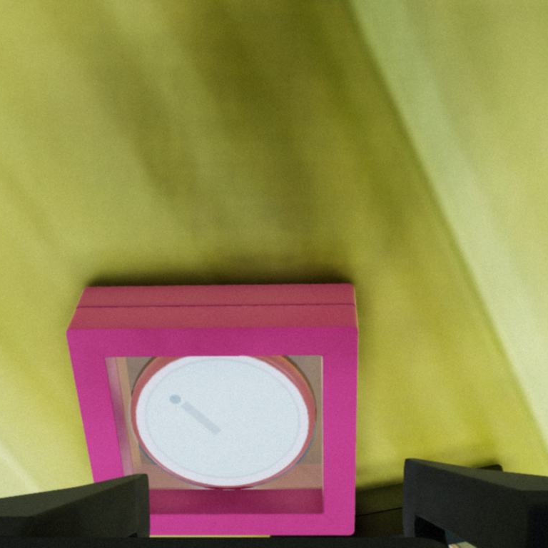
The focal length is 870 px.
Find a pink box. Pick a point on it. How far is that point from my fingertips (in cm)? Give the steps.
Where the fingertips would meet: pixel (276, 496), depth ~ 18.0 cm
Pink box: pixel (285, 349), depth ~ 20.1 cm
Forward = object depth - fingertip depth = 20.1 - 18.0 = 2.1 cm
Right of the fingertips ~ 0.2 cm
Down from the fingertips ~ -2.8 cm
Total distance = sqrt(forward**2 + right**2 + down**2) = sqrt(2.1**2 + 0.2**2 + (-2.8)**2) = 3.5 cm
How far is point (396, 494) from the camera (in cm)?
24.3
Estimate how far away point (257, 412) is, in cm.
22.0
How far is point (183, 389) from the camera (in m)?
0.22
